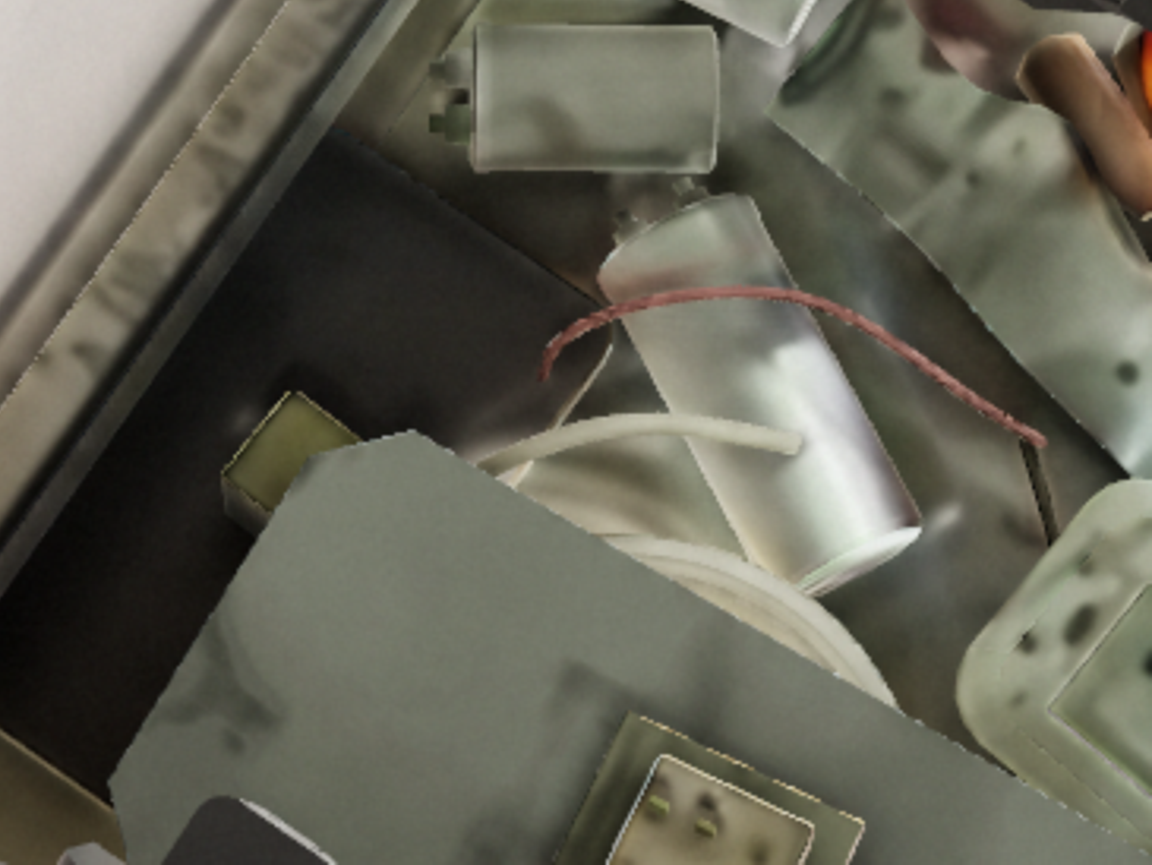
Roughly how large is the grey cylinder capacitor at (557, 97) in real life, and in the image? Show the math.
True span ~ 5.3 cm
Opposite edges: (470, 96), (719, 99)
Span in the image = sqrt((719 - 470)**2 + (99 - 96)**2) = 249 px
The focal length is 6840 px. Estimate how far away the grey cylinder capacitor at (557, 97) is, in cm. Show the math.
Depth = focal length * true span / span in the image = 6840 * 5.3 / 249 = 145.6 cm
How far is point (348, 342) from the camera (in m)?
1.477
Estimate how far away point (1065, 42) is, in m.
1.484
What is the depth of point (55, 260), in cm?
145.9
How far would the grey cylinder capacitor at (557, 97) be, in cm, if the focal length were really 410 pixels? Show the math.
Depth = focal length * true span / span in the image = 410 * 5.3 / 249 = 8.7 cm
